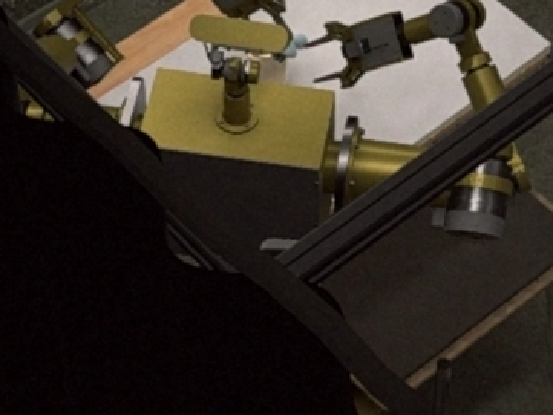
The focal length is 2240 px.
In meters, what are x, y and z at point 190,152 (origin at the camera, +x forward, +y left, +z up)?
(3.568, 0.136, 0.088)

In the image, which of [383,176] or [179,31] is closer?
[383,176]

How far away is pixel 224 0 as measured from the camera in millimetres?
4073

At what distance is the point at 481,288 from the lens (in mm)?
4415

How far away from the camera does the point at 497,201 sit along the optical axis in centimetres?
360.5

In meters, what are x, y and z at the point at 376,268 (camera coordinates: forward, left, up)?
(4.447, -0.198, -0.122)

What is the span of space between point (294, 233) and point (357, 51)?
555 millimetres

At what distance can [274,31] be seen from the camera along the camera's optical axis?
3.486m

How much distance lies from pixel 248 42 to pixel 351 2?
3.616 ft

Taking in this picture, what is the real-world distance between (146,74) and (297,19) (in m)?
0.334

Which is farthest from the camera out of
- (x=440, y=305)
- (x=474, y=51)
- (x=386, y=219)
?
(x=440, y=305)

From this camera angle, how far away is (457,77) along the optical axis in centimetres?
444.2

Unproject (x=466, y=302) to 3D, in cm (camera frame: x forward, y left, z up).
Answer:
(439.6, -37.3, -18.7)

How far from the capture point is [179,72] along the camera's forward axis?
3666 mm

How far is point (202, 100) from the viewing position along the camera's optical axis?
3631mm

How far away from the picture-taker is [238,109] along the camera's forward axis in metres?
3.560

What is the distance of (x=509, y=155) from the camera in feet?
11.900

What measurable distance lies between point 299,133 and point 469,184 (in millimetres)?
285

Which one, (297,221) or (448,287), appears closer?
(297,221)

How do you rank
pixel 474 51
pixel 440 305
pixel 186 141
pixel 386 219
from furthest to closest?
pixel 440 305, pixel 474 51, pixel 186 141, pixel 386 219

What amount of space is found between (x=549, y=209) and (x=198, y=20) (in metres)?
1.267

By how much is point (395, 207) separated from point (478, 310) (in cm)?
197.0

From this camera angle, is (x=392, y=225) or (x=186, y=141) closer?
(x=392, y=225)
